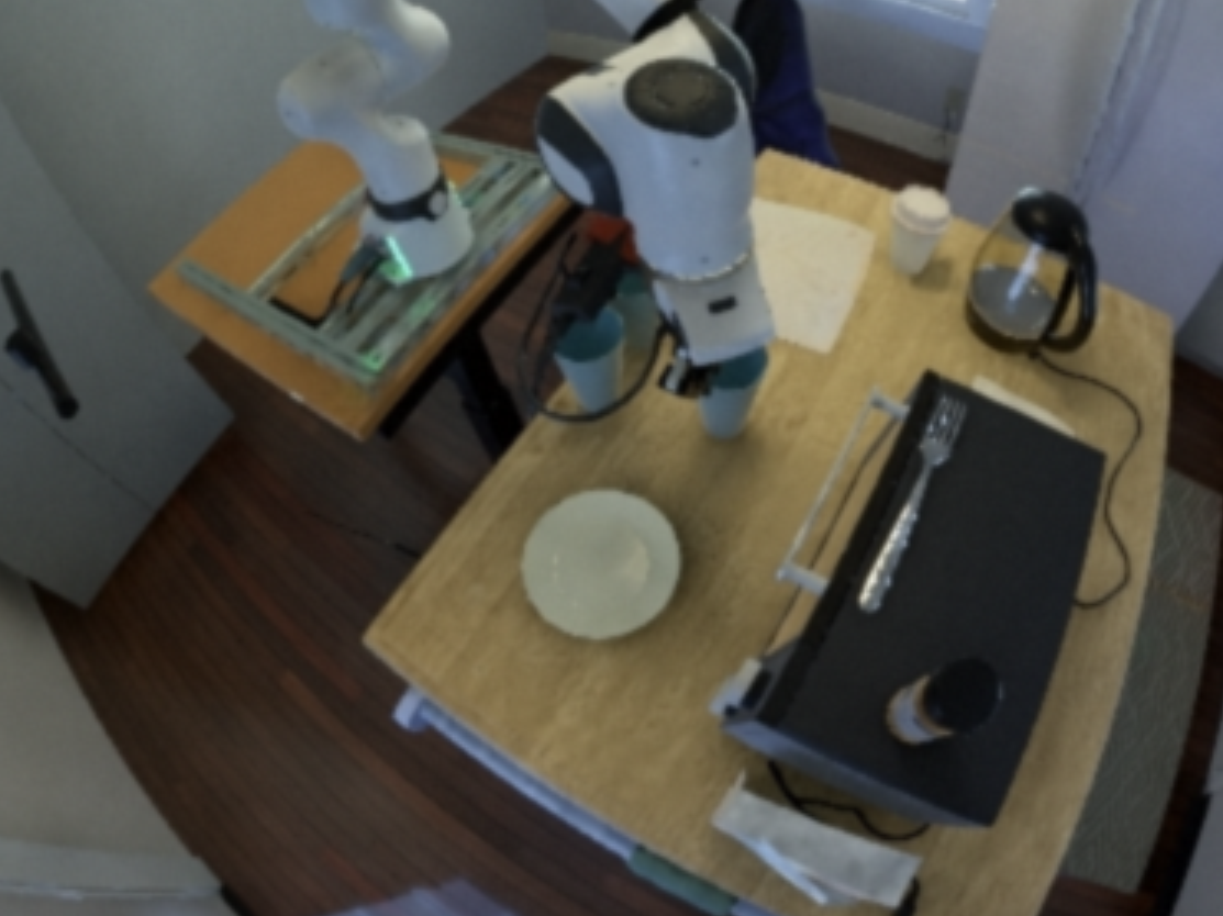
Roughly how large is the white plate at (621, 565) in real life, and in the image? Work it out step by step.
Real size ≈ 17.2 cm
Edge pixels: (521, 565), (679, 565)
Size in the image = 679 - 521 = 158 px
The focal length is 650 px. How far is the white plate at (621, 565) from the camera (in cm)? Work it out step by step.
Distance from the camera = focal length × real size / size in the image = 650 × 17.2 / 158 = 70.8 cm
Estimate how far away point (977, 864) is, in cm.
47.8
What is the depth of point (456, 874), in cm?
116.2
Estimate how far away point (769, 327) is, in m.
0.456
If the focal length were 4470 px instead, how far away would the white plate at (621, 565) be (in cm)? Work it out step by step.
Distance from the camera = focal length × real size / size in the image = 4470 × 17.2 / 158 = 486.6 cm
